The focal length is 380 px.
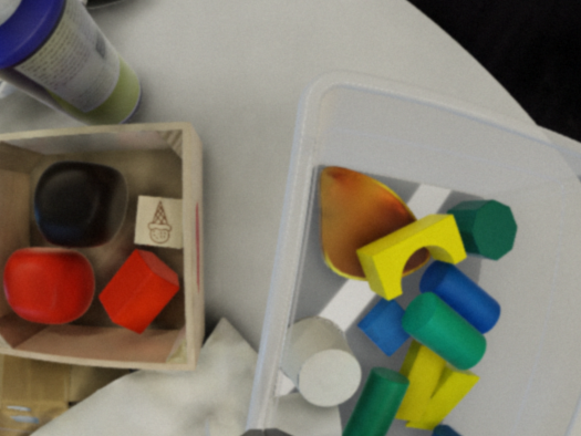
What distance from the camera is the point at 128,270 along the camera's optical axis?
20.6 centimetres

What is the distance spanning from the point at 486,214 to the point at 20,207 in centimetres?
31.0

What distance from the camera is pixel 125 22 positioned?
23.1cm

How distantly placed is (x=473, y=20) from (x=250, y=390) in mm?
1352

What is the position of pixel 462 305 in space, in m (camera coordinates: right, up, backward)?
(0.118, -0.059, -0.236)

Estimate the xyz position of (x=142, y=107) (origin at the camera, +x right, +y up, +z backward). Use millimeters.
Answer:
(-99, 76, -235)

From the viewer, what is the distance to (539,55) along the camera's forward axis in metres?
1.135

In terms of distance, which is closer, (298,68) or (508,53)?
(298,68)

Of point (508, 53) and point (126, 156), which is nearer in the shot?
point (126, 156)

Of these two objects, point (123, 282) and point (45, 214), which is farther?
point (123, 282)

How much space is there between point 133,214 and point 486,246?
233 millimetres

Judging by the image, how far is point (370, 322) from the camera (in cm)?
24.1

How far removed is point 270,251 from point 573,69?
64.14 inches

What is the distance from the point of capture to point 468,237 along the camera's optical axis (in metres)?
0.230

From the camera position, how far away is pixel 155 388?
18.6 centimetres

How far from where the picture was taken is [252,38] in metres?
0.245

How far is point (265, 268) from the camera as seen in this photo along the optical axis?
247 millimetres
